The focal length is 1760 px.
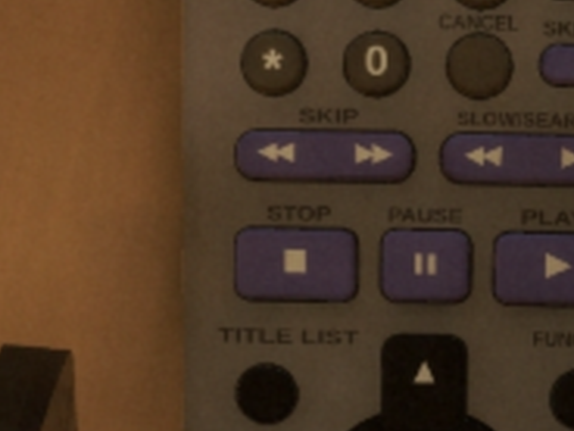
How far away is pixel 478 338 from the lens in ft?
0.602

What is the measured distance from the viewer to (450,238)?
181 millimetres

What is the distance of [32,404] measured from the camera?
0.503 ft

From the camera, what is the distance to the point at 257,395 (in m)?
0.184

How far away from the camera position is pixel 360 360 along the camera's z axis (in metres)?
0.184

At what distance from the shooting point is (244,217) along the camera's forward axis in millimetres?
184

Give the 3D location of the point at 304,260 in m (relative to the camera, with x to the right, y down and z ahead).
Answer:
(0.002, 0.005, 0.182)

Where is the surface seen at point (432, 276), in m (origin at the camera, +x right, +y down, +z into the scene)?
(0.015, 0.006, 0.182)

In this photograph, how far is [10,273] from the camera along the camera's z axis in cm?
20.8

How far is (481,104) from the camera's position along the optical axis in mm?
182

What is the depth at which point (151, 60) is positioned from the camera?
0.667 feet
